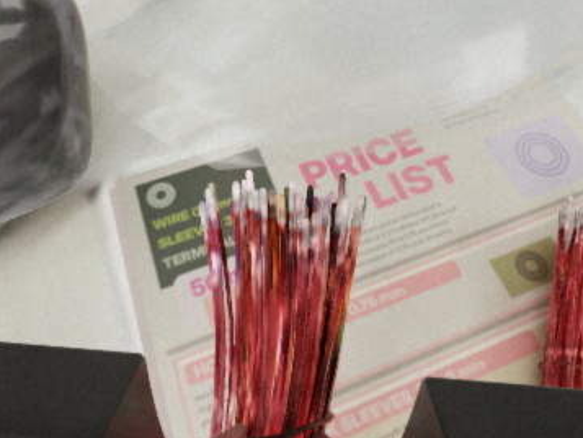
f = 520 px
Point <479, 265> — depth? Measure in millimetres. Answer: 279 millimetres
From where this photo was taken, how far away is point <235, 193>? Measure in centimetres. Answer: 15.8 centimetres
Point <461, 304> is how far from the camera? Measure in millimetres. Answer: 268 millimetres
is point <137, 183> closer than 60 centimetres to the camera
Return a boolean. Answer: true
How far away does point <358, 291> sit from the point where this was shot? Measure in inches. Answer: 10.6 inches
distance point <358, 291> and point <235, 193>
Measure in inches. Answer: 5.1 inches
